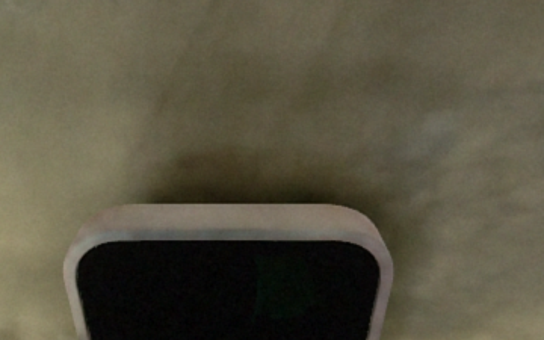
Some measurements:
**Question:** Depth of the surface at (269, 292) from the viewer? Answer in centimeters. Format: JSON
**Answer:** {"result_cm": 10.0}

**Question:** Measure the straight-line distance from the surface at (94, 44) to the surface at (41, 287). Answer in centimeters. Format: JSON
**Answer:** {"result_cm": 7.6}

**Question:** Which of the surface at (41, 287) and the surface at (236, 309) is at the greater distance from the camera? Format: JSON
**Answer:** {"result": "surface at (41, 287)"}

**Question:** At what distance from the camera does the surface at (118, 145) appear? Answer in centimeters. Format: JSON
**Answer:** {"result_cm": 10.8}

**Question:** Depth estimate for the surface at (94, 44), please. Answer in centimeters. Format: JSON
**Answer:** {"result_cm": 9.7}

